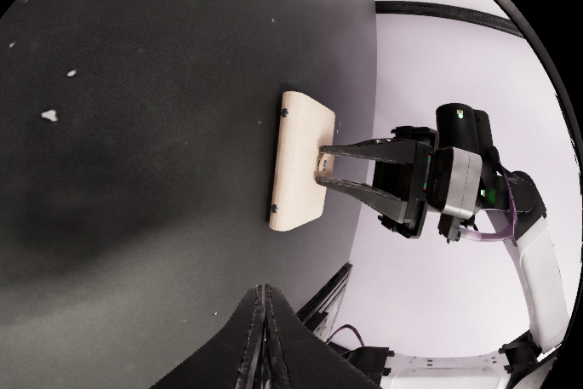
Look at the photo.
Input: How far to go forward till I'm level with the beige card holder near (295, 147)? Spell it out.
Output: four inches
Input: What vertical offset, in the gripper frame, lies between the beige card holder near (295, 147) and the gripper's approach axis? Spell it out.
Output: two inches up
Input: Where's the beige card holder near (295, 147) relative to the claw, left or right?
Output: right
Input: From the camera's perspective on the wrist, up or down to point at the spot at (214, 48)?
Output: up
